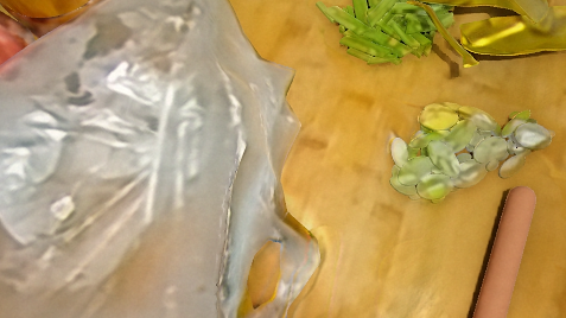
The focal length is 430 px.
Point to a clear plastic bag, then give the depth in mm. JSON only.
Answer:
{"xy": [129, 261], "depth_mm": 225}

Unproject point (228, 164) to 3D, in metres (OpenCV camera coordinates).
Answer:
(-0.023, 0.004, 0.206)

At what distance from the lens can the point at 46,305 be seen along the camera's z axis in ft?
0.744

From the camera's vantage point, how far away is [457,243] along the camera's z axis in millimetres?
270

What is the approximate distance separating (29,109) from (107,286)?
95 millimetres

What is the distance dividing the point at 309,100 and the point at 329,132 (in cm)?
3.1

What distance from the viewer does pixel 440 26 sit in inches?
12.27

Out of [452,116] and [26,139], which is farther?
[452,116]

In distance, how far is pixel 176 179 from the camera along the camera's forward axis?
0.716ft

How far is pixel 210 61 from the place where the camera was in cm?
24.6

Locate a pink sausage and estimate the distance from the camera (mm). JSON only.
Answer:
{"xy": [514, 229], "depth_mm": 251}

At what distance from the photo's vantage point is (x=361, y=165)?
30.5cm

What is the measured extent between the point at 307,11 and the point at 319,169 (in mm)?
139

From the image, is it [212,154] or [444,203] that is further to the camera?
[444,203]

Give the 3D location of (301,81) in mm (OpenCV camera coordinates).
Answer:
(18, -57, 342)

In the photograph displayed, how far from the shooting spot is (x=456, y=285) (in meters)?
0.259

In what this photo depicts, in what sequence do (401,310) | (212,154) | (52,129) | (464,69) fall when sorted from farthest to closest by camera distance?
1. (464,69)
2. (401,310)
3. (52,129)
4. (212,154)

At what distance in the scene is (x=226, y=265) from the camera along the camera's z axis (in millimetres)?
247

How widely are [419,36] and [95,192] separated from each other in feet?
0.815
